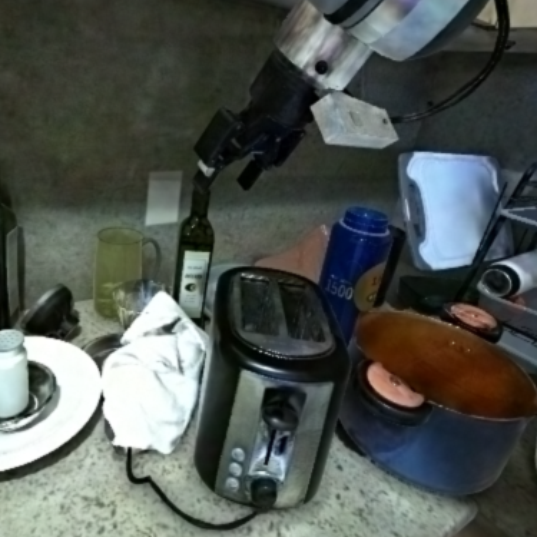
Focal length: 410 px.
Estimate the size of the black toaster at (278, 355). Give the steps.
Real span ≈ 28.4 cm
Opposite edges: (257, 508), (291, 272)
Apparent span = √((291 − 257)² + (508 − 272)²) = 238 px
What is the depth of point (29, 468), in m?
0.463
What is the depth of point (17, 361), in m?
0.493
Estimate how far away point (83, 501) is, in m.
0.436
